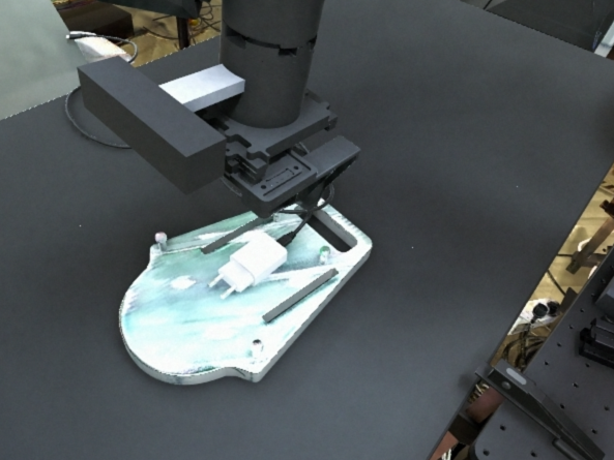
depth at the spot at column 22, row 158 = 596 mm.
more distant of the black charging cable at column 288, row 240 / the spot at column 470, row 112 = The spot at column 470, row 112.
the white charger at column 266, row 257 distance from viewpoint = 475 mm.
